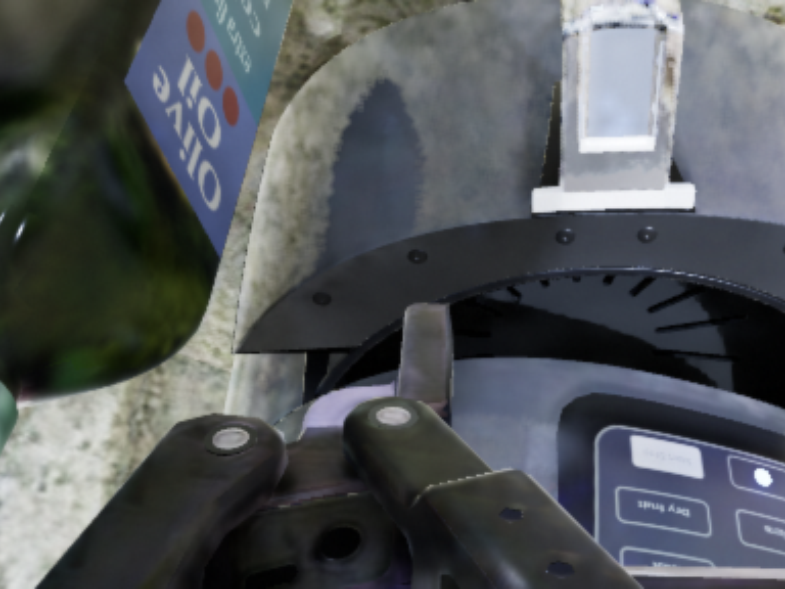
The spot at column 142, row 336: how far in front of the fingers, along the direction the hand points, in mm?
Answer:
56 millimetres along the approach axis.
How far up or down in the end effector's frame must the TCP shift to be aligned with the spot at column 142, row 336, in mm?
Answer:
It's 22 millimetres down.
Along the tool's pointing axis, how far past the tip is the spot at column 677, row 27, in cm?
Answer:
10.8 centimetres more.
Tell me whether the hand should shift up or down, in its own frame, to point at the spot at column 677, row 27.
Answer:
Shift up.
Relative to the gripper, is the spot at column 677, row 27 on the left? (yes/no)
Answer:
No.
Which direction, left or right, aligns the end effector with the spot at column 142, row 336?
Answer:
The answer is left.
